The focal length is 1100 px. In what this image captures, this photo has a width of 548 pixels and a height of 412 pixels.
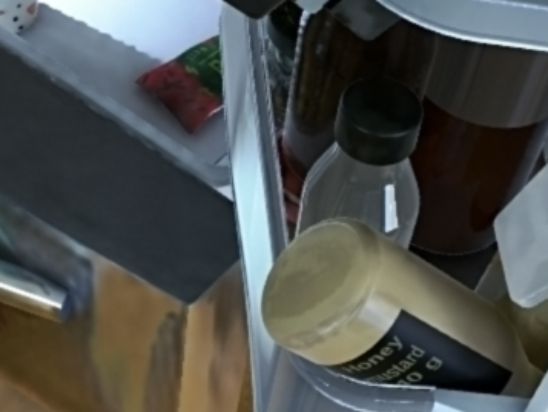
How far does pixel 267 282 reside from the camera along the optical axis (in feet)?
1.341

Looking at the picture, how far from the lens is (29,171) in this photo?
674 mm

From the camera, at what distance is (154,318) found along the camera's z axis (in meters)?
0.656

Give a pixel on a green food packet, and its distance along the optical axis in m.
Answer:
[200, 63], 0.936 m

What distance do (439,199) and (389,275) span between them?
0.152 m

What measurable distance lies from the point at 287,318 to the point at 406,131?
7.9cm

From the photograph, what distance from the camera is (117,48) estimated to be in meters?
0.970

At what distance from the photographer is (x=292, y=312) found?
15.43 inches

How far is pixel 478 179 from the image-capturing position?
50.8 centimetres

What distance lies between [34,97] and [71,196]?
85 mm

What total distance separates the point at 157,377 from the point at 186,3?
428 millimetres

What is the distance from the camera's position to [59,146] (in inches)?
27.12

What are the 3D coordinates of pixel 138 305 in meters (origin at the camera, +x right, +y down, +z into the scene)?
(-0.079, 0.058, 0.655)

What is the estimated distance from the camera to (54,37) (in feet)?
3.181

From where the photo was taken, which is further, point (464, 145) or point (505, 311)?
point (464, 145)

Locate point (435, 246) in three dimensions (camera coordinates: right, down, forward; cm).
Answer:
(8.1, 2.0, 55.0)

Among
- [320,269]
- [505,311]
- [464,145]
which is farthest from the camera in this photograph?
[464,145]

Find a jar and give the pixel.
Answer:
(375, 315)
